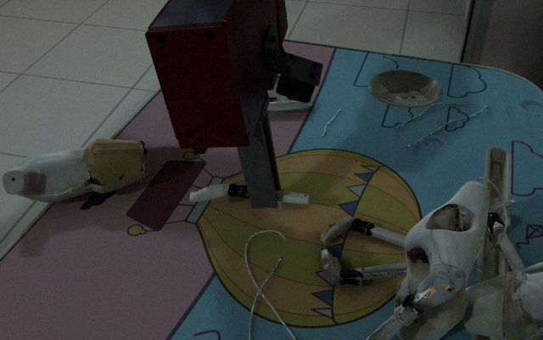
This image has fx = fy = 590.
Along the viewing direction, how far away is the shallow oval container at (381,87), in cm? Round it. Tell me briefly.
67 centimetres, roughly.
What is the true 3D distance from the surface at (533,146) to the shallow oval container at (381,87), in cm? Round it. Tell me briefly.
Roughly 18 centimetres.
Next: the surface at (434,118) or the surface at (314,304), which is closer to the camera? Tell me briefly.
Going with the surface at (314,304).
